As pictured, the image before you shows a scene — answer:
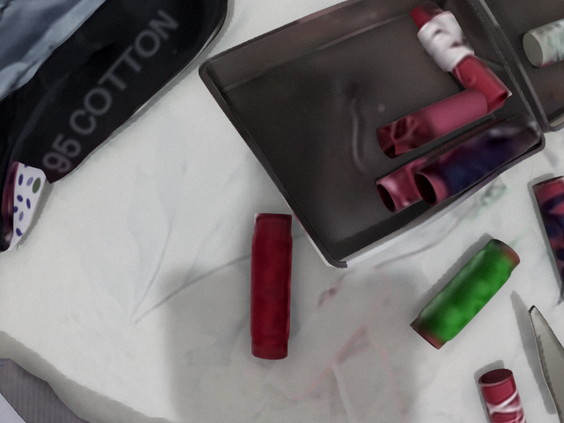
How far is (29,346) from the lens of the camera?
0.592ft

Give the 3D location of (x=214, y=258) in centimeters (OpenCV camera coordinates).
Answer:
(-2.9, 2.0, 16.8)

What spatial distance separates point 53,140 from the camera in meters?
0.164

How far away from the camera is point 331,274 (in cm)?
16.1

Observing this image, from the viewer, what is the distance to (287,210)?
0.165 m

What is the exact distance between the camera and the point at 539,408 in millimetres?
144

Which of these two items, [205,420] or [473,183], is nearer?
[473,183]

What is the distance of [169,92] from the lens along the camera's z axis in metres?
0.175

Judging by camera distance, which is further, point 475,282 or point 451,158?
point 475,282

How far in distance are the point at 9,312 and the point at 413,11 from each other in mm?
251

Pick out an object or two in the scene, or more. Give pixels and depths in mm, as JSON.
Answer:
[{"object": "dark blue spool", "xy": [440, 184], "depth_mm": 115}, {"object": "red thread spool", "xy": [269, 307], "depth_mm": 149}, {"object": "green thread spool", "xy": [455, 302], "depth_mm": 138}, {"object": "garment", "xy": [9, 184], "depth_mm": 168}]

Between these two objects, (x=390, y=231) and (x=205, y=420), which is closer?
(x=390, y=231)

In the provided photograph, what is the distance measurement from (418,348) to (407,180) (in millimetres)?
75

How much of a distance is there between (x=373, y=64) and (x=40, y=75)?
154 mm

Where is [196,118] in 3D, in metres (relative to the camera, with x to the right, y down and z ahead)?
(-0.039, -0.041, 0.173)

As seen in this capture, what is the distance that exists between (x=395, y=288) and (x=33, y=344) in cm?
18.9

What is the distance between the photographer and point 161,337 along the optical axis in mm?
170

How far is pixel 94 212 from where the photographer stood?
0.178 m
